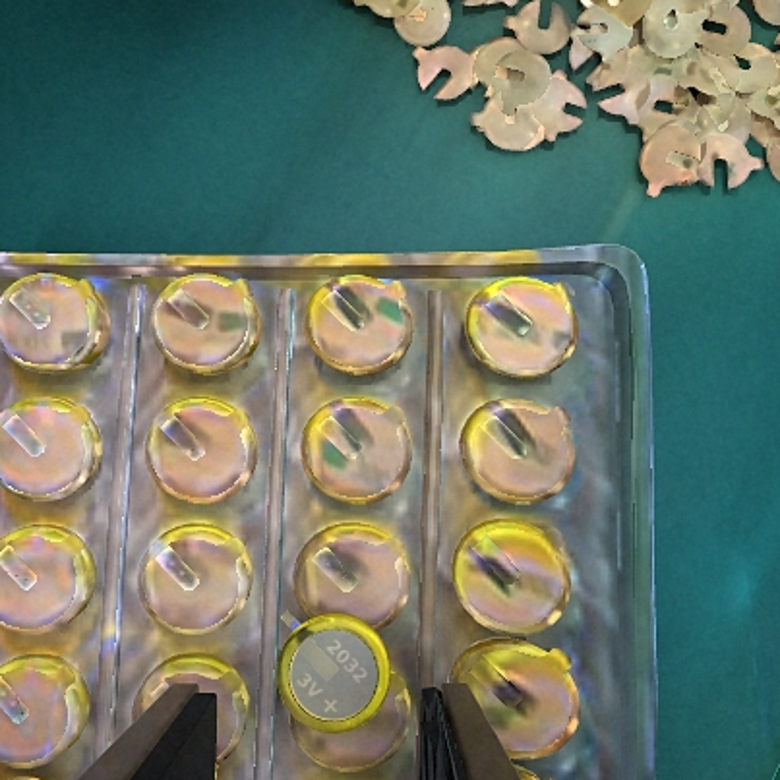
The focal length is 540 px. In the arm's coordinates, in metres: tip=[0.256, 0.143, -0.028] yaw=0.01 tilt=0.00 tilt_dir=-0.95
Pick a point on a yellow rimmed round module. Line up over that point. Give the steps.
Yellow rimmed round module: pixel (343, 678)
Spot straight below the gripper: (330, 686)
Gap right in the image: about 0.002 m
Gap up in the image: about 0.002 m
Image right, in the arm's axes = (cos(yaw), sin(yaw)) = (cos(0.01), sin(0.01)) = (1.000, 0.010)
Image up, in the arm's axes = (-sin(yaw), cos(yaw)) = (-0.010, 1.000)
Move = gap right * image right + gap up * image up = 0.002 * (1.000, 0.010) + 0.002 * (-0.010, 1.000) = (0.002, 0.002) m
Goal = tip + move = (0.256, 0.143) + (0.002, 0.002) = (0.258, 0.145) m
Distance to move = sqrt(0.002^2 + 0.002^2) = 0.003 m
Already lined up (within 0.02 m)? 0.003 < 0.02, so yes
